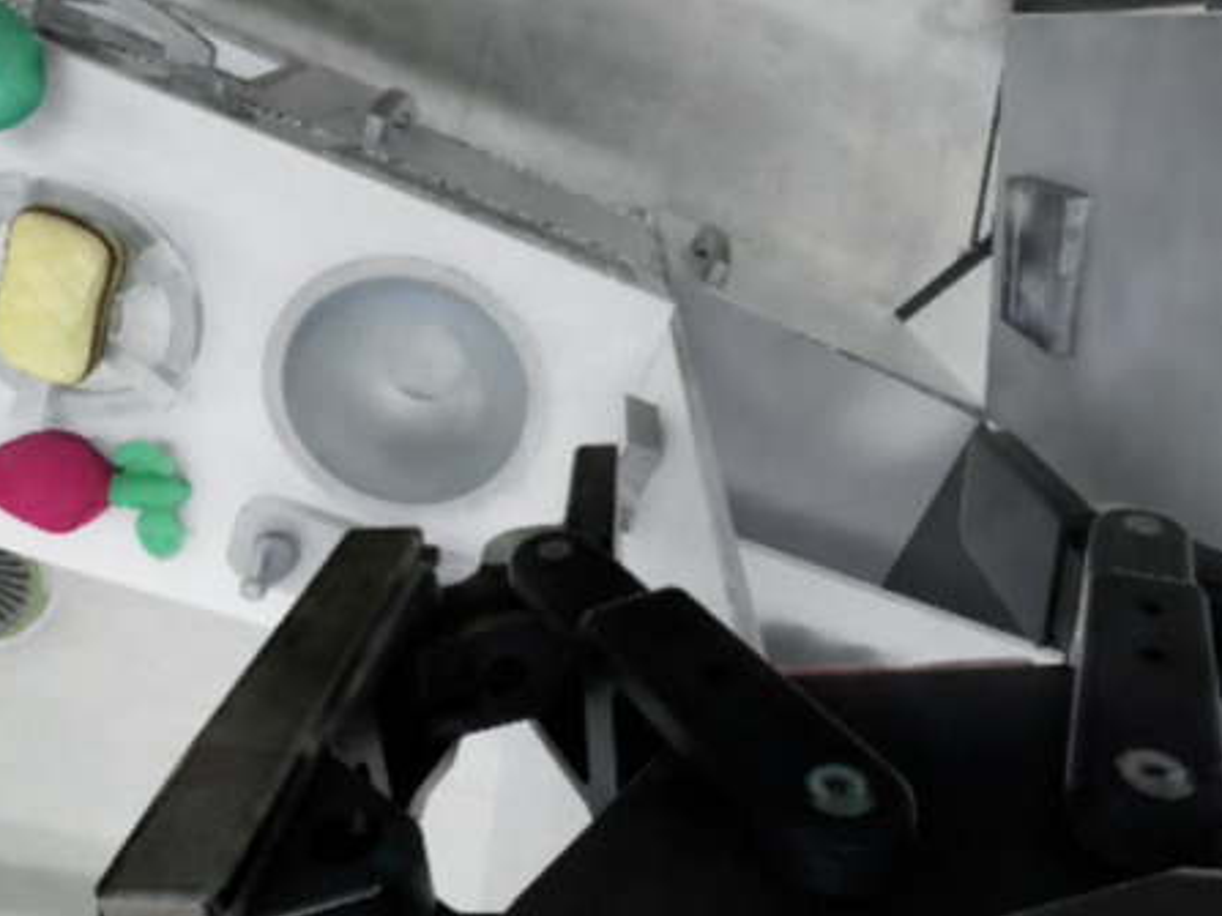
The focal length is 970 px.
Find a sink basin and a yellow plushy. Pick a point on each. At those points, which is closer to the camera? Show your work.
Sink basin: at (362, 400), depth ≈ 63.0 cm
Yellow plushy: at (39, 263), depth ≈ 46.9 cm
Compare the depths: 46.9 < 63.0
Answer: yellow plushy
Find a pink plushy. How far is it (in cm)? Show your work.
Location: (53, 490)
Edge pixels: (67, 533), (89, 440)
Size in the image = sqrt((89 - 67)^2 + (533 - 440)^2) = 96 px
True size ≈ 5.8 cm
Distance = focal length * true size / size in the image = 970 * 5.8 / 96 = 58.6 cm
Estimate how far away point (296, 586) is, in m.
0.614
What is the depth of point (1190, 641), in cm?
9.5
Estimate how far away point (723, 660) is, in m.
0.093
